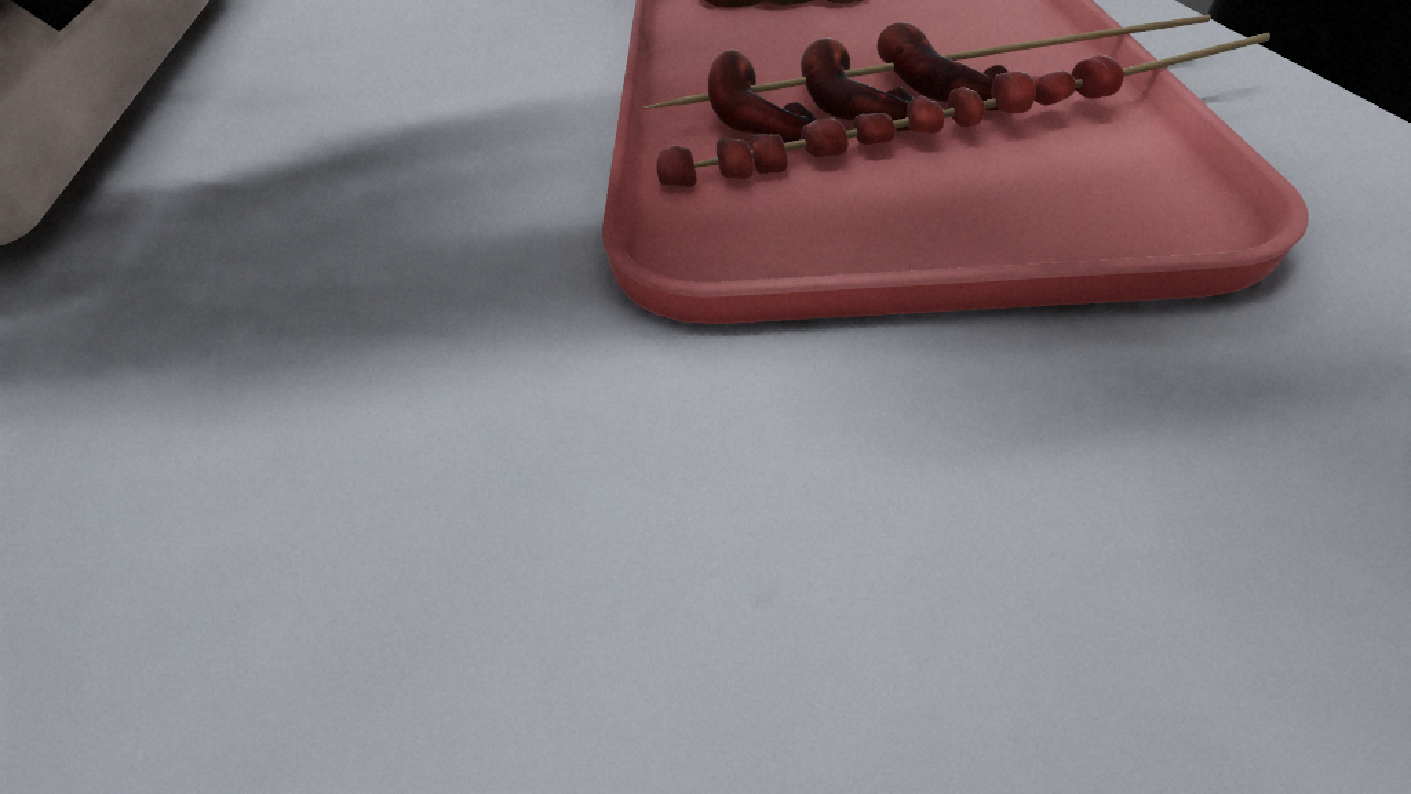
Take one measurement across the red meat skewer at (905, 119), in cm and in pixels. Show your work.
Physical span ≈ 24.1 cm
Opposite edges: (657, 174), (1268, 39)
Span in pixels = √((1268 - 657)² + (174 - 39)²) = 626 px
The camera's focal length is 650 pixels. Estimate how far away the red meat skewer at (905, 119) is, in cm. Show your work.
Distance from the camera = focal length × physical span / span in pixels = 650 × 24.1 / 626 = 25.0 cm
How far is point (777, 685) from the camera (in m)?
0.129
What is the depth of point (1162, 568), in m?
0.139
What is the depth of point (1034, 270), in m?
0.181
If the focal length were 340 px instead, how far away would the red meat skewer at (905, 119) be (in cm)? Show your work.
Distance from the camera = focal length × physical span / span in pixels = 340 × 24.1 / 626 = 13.1 cm
